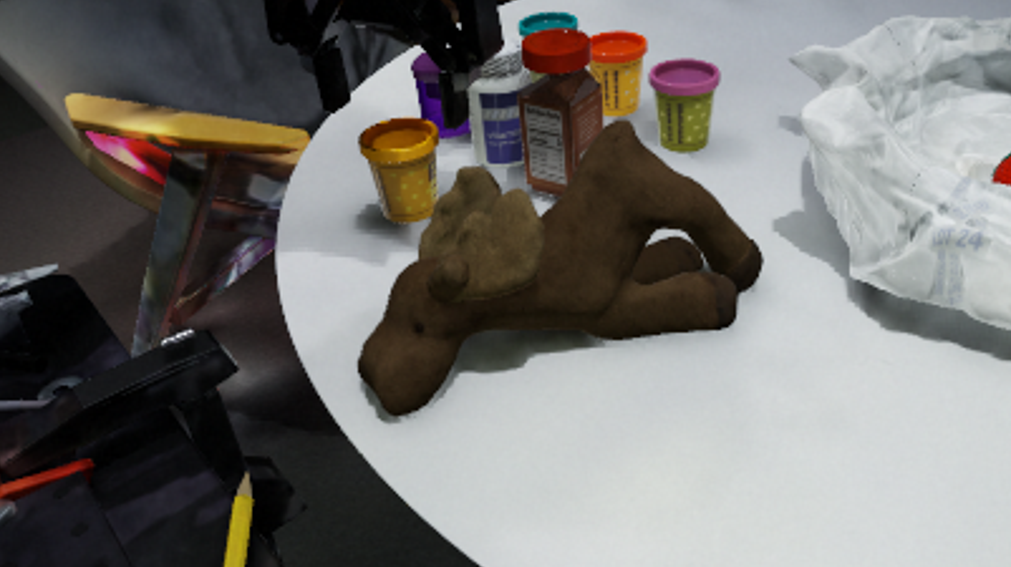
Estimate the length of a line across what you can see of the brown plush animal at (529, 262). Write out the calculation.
Real size ≈ 18.2 cm
Edge pixels: (386, 301), (725, 209)
Apparent size = √((725 - 386)² + (301 - 209)²) = 351 px
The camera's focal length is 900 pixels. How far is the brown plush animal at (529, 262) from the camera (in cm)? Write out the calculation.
Depth = focal length · real size / apparent size = 900 · 18.2 / 351 = 46.7 cm
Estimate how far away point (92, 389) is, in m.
0.384
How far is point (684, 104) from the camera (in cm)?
63.5
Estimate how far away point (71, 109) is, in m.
1.243
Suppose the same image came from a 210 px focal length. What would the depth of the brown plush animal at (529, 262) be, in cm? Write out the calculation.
Depth = focal length · real size / apparent size = 210 · 18.2 / 351 = 10.9 cm
